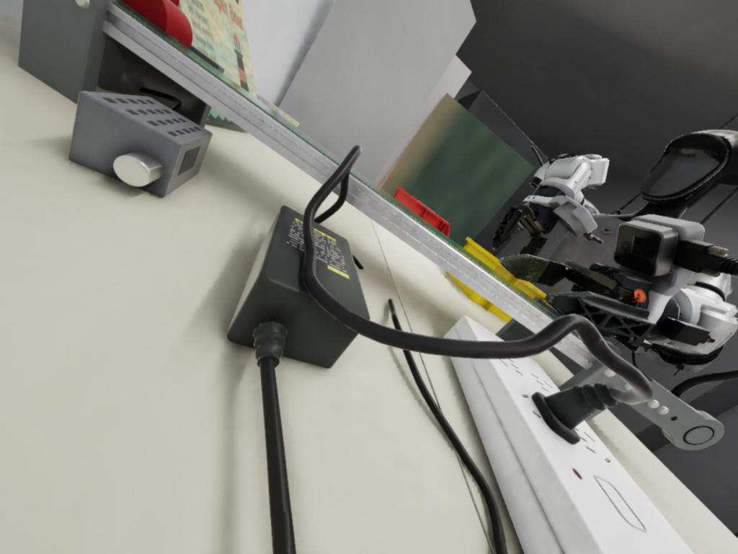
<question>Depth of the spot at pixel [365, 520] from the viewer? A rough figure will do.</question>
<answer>Approximately 7 cm</answer>
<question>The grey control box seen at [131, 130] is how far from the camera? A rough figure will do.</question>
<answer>Approximately 11 cm</answer>
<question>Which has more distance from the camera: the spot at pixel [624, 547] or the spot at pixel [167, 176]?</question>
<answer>The spot at pixel [167, 176]</answer>
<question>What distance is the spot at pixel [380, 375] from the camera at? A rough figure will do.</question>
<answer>Approximately 12 cm</answer>
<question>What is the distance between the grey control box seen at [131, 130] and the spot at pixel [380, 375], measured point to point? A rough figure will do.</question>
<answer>Approximately 16 cm</answer>
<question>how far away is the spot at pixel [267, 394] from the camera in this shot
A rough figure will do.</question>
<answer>Approximately 6 cm</answer>
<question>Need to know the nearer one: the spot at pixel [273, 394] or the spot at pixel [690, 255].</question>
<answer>The spot at pixel [273, 394]</answer>
